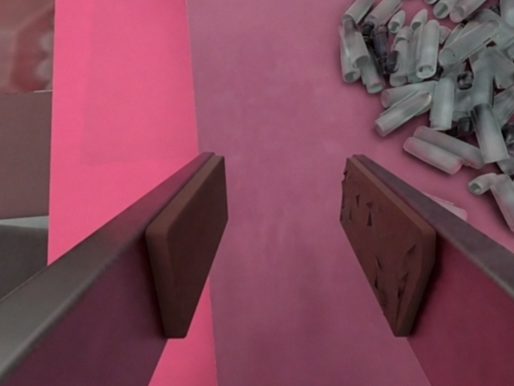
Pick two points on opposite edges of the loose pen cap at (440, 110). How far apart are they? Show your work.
True span ≈ 3.0 cm
Opposite edges: (439, 129), (444, 77)
Apparent span = sqrt((444 - 439)^2 + (129 - 77)^2) = 52 px
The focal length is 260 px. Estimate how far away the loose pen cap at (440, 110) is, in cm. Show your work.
Distance = focal length * true span / apparent span = 260 * 3.0 / 52 = 15.0 cm
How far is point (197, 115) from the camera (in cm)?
16.1
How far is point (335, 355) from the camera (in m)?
0.133
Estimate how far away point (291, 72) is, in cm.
17.0
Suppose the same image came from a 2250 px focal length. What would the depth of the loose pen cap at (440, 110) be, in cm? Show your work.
Distance = focal length * true span / apparent span = 2250 * 3.0 / 52 = 129.8 cm
